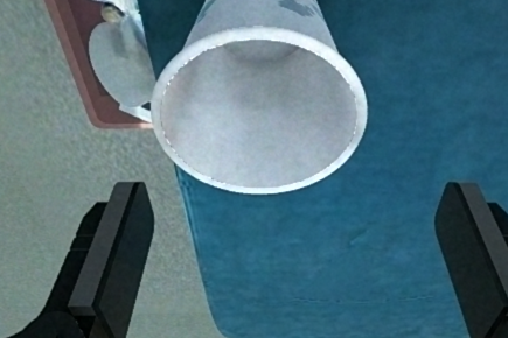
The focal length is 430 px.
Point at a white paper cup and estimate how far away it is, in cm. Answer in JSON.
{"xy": [277, 69], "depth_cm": 22.1}
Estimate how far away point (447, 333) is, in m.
0.451
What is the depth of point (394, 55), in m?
0.234
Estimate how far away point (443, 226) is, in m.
0.125
